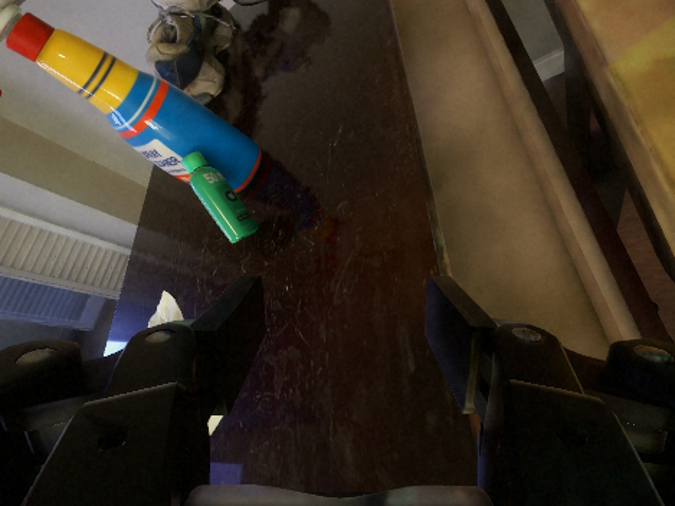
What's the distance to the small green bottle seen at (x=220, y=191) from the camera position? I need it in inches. 12.7 inches
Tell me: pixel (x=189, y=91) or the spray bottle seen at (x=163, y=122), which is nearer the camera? the spray bottle seen at (x=163, y=122)
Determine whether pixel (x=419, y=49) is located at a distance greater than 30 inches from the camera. no
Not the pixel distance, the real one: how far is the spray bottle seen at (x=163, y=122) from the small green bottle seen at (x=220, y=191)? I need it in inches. 3.2 inches
